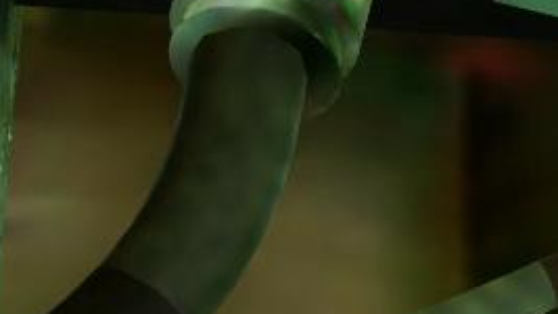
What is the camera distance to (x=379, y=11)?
0.411 m

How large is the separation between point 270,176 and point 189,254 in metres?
0.015

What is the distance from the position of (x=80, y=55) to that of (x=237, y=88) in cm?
10.3

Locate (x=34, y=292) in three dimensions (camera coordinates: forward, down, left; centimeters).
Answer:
(42.9, 1.9, 3.4)

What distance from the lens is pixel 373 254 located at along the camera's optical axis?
17.20 inches

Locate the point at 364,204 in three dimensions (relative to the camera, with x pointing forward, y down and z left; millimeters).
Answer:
(441, 7, -12)

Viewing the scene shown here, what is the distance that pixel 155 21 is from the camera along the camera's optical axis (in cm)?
45.5

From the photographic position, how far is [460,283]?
0.436 m

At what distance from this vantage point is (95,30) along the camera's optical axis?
454mm

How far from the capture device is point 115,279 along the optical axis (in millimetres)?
340

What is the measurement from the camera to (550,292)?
346 millimetres

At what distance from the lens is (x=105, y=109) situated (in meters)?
0.446

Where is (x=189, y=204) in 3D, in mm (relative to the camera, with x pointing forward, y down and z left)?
(343, 5, 10)

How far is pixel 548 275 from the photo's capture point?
346 millimetres
